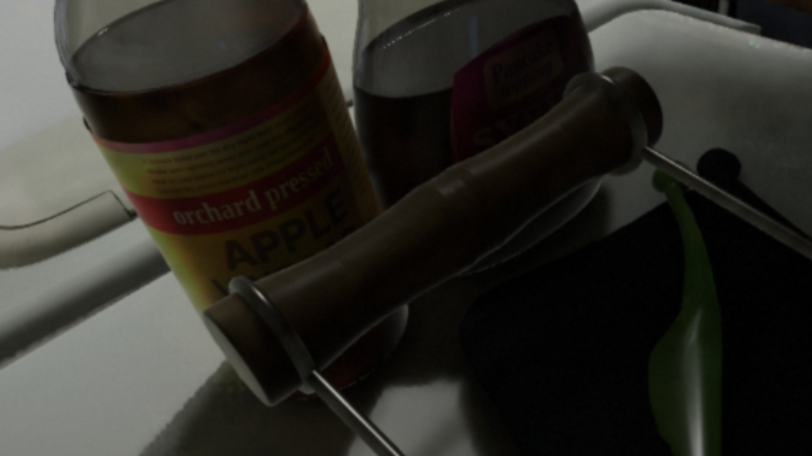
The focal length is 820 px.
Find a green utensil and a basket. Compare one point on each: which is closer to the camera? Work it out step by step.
Green utensil: pixel (679, 411), depth ≈ 22.2 cm
Basket: pixel (624, 110), depth ≈ 15.7 cm
Depths: 15.7 < 22.2
Answer: basket
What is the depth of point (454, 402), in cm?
26.4
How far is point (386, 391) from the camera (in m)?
0.273
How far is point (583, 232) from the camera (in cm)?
32.1
